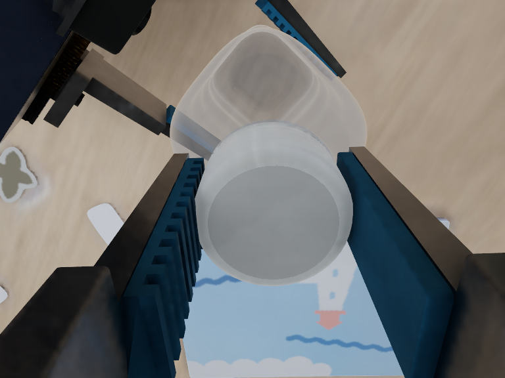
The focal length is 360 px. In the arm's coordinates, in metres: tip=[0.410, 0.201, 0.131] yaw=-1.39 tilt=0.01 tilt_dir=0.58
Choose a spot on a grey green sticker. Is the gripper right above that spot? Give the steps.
Grey green sticker: at (15, 164)
Where the gripper would land: (259, 74)
Offset right in the image ≈ -0.209 m
Offset up in the image ≈ -0.065 m
Image right, in the arm's axes = (cos(yaw), sin(yaw)) = (cos(-1.39), sin(-1.39)) = (0.180, -0.984)
Image up, in the arm's axes = (-sin(yaw), cos(yaw)) = (0.984, 0.180)
Move = offset right × image right + offset up × image up = -0.209 × (0.180, -0.984) + (-0.065) × (0.984, 0.180) = (-0.102, 0.194) m
Target = tip + move = (0.410, 0.201) + (-0.102, 0.194) = (0.308, 0.395) m
Length of the move = √((-0.102)² + 0.194²) = 0.219 m
Lined up (within 0.02 m)? 0.219 ≥ 0.02, so no
